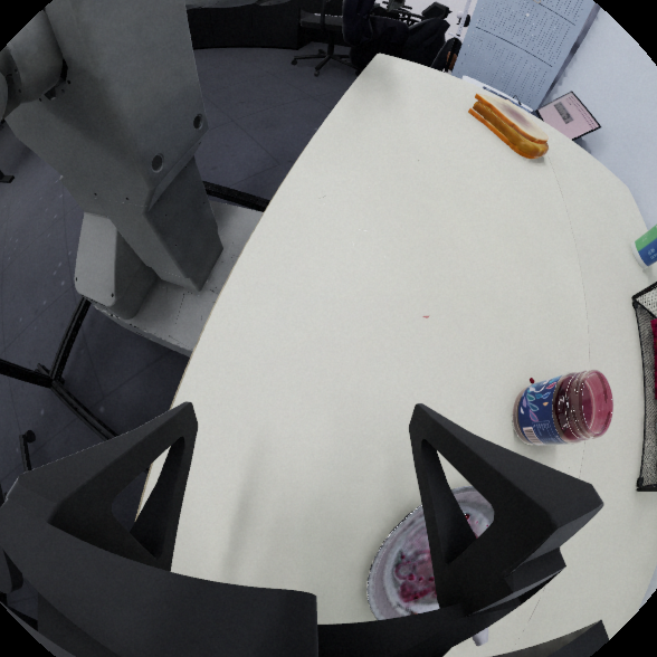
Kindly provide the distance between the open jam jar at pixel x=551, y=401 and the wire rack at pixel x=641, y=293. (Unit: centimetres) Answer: about 36.4 centimetres
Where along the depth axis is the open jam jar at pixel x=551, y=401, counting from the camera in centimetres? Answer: about 17.3 centimetres
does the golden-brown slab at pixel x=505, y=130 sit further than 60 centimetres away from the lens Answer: no
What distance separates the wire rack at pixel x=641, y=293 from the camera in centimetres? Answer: about 27.1 centimetres
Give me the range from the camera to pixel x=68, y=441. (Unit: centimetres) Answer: about 78.8 centimetres
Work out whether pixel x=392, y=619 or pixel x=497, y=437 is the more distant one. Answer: pixel x=497, y=437
